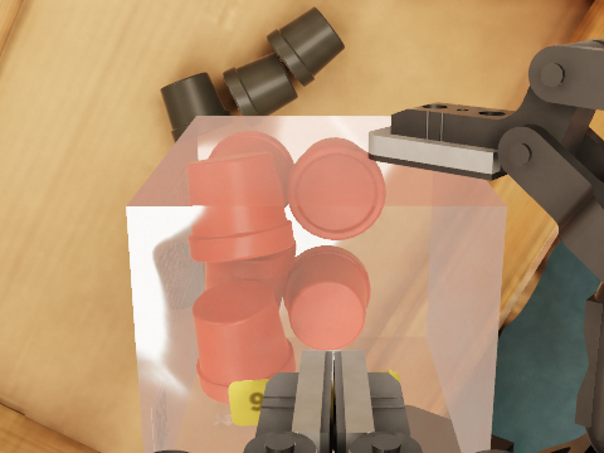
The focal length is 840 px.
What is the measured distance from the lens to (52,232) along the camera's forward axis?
17.61 inches

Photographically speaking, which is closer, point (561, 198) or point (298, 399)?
point (298, 399)

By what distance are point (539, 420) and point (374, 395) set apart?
33.1 cm

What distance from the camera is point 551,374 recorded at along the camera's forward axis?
18.08 inches

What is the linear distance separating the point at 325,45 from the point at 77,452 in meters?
0.263

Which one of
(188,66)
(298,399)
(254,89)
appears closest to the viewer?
(298,399)

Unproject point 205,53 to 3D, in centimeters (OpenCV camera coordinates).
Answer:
(-4.7, -8.5, 41.6)

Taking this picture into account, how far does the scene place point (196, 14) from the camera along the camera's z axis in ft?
1.347

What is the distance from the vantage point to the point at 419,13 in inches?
15.92

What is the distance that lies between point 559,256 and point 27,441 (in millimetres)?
302

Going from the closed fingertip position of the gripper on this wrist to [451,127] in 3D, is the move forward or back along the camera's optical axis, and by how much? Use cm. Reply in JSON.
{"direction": "forward", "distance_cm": 2.3}

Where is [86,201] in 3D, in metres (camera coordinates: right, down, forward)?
(-0.111, -0.013, 0.441)

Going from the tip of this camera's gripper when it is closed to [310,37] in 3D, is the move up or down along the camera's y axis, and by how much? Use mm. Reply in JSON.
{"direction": "up", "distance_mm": 124}

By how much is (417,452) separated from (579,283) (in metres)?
0.331

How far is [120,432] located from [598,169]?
0.356 metres

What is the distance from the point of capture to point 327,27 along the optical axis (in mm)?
384

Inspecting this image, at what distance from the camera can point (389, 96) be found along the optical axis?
41.7 cm

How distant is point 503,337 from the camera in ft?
1.491

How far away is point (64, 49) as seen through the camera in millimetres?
419

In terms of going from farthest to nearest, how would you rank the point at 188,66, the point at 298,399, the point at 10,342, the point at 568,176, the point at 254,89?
1. the point at 10,342
2. the point at 188,66
3. the point at 254,89
4. the point at 568,176
5. the point at 298,399

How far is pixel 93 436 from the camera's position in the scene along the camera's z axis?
481 millimetres

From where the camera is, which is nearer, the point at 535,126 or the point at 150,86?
the point at 535,126

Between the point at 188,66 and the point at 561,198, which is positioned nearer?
the point at 561,198

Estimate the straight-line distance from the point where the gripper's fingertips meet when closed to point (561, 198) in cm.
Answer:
6.7

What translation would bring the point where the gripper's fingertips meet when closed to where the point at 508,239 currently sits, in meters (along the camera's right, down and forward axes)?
(0.081, -0.032, 0.174)

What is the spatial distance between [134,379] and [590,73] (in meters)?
0.354

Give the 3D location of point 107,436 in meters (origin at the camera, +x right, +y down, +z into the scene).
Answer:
(-0.110, 0.118, 0.481)
